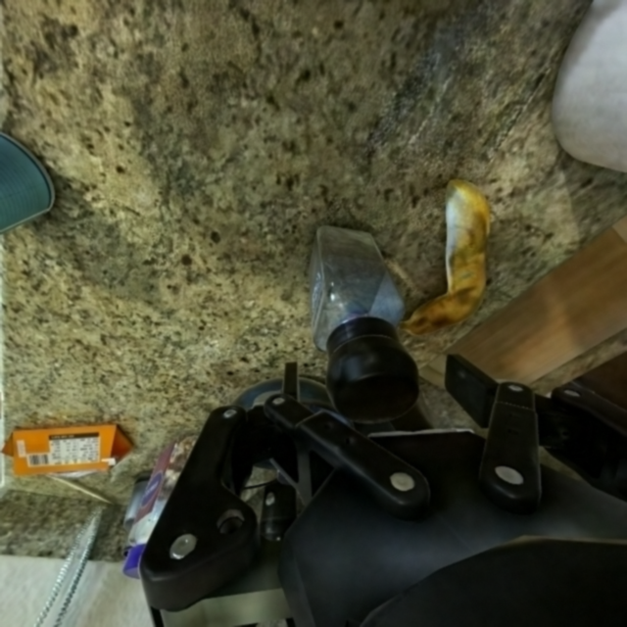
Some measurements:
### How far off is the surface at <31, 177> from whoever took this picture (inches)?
8.3 in.

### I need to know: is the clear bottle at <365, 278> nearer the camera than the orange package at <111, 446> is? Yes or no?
Yes.

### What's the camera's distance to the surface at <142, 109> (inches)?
8.1 in.

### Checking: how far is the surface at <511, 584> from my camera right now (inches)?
1.2 in.

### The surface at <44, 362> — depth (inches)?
14.4 in.

